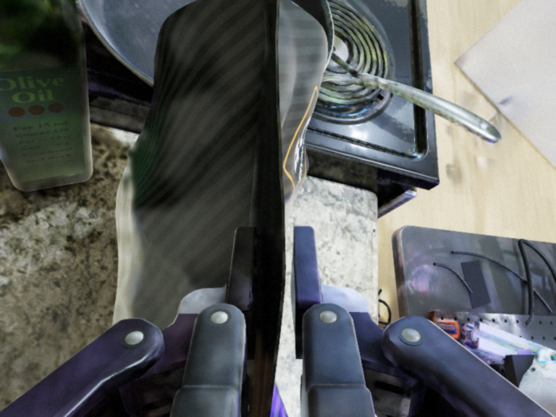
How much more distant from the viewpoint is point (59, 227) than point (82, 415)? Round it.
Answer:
approx. 34 cm
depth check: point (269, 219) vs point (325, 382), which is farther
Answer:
point (269, 219)
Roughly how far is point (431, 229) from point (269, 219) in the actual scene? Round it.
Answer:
approx. 66 cm
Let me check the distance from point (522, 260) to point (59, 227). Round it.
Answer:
approx. 76 cm
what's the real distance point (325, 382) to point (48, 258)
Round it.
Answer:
approx. 40 cm
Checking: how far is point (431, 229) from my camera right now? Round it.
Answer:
approx. 74 cm
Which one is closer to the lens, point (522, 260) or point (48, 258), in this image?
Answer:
point (48, 258)
